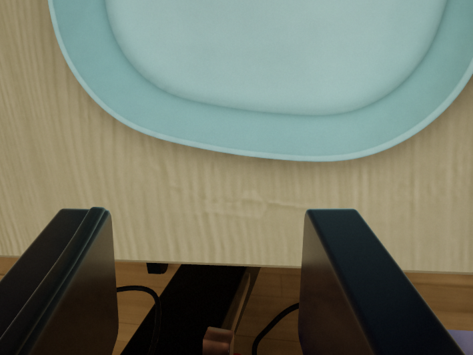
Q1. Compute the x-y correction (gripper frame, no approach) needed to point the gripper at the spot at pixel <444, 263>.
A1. It's 11.3 cm to the right and 7.9 cm down in the gripper's frame.

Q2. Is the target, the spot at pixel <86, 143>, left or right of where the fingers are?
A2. For the spot at pixel <86, 143>, it's left.

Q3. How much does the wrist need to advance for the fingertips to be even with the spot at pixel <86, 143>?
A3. Approximately 20.0 cm.

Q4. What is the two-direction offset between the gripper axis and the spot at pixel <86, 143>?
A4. The in-plane displacement from the gripper axis to the spot at pixel <86, 143> amounts to 7.2 cm to the left and 3.1 cm down.

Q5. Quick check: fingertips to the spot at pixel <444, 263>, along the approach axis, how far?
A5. 15.0 cm.

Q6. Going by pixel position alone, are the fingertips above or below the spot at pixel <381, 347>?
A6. In the photo, the fingertips are above the spot at pixel <381, 347>.

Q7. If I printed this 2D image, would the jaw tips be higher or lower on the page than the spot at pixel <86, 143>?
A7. The jaw tips are lower in the 2D image.

